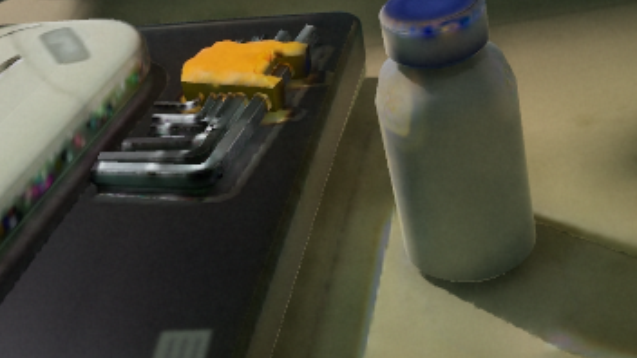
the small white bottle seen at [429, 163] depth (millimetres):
309
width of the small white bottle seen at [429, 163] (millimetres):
43
